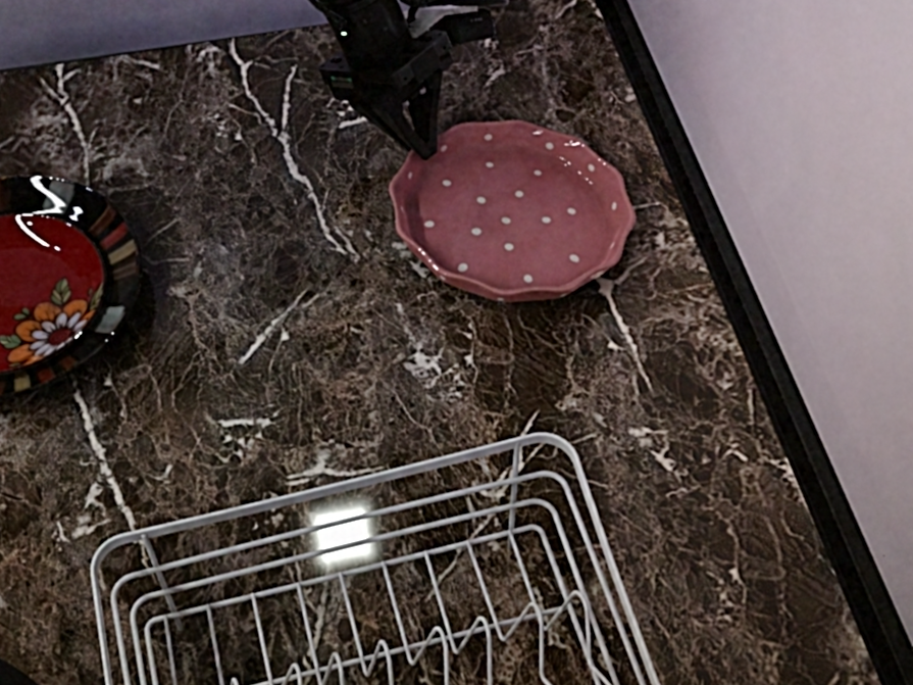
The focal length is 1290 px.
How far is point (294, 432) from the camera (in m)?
0.96
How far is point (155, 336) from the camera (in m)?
1.02
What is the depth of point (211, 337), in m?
1.01
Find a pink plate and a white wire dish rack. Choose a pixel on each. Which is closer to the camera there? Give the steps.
Pink plate: at (458, 211), depth ≈ 105.6 cm
White wire dish rack: at (178, 524), depth ≈ 78.8 cm
Compare the depths: 78.8 < 105.6
Closer to the camera: white wire dish rack
